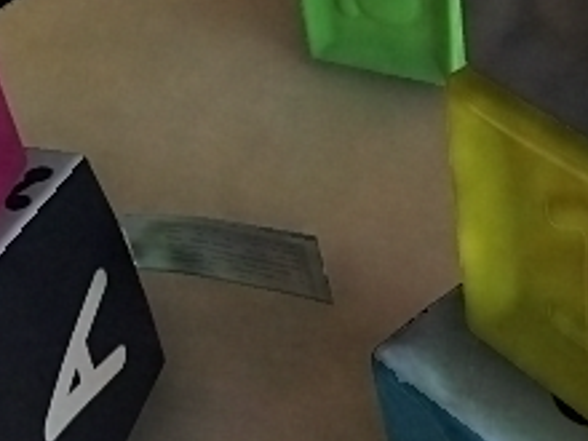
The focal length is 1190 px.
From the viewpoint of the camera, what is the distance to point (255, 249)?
0.293 m

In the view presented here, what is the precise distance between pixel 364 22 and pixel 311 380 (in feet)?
0.461

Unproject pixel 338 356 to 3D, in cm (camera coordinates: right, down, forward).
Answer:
(1.1, 3.6, 31.8)

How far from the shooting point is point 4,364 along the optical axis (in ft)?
0.804

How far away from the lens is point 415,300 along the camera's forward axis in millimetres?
328

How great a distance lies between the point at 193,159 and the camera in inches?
15.37

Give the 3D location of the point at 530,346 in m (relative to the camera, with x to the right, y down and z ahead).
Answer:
(0.038, 0.020, 0.197)

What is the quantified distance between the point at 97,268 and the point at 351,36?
0.522 ft

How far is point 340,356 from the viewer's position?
31.7 centimetres

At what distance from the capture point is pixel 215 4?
46.1cm

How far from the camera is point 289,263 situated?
0.296 m

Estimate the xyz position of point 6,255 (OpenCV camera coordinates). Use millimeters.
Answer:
(-61, 7, 250)

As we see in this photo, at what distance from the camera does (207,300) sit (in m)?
0.340

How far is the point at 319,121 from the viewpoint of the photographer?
0.394m
